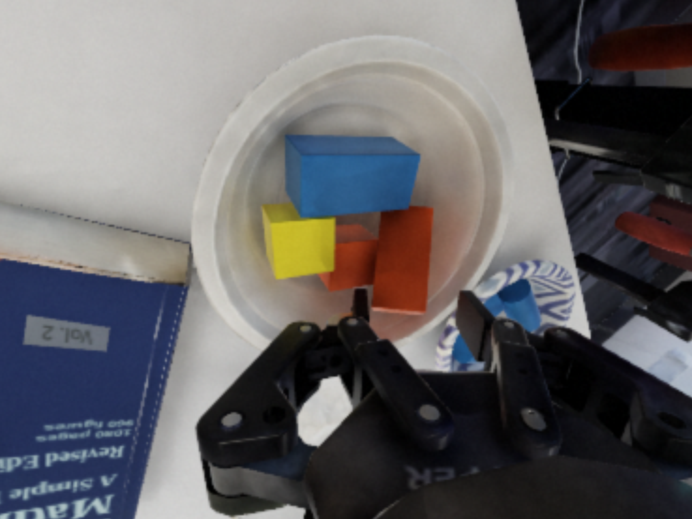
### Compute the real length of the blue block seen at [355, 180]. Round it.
The span of the blue block seen at [355, 180] along its longest direction is 7 cm.

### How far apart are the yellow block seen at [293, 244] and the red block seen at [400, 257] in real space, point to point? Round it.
The estimated distance from the red block seen at [400, 257] to the yellow block seen at [293, 244] is 6 cm.

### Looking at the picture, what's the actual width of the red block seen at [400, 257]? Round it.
The red block seen at [400, 257] is approximately 3 cm in width.

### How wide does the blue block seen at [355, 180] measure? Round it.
Edge to edge, the blue block seen at [355, 180] spans 4 cm.

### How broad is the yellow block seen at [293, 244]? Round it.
Edge to edge, the yellow block seen at [293, 244] spans 3 cm.

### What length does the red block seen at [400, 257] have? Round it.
Lengthwise, the red block seen at [400, 257] comes in at around 6 cm.

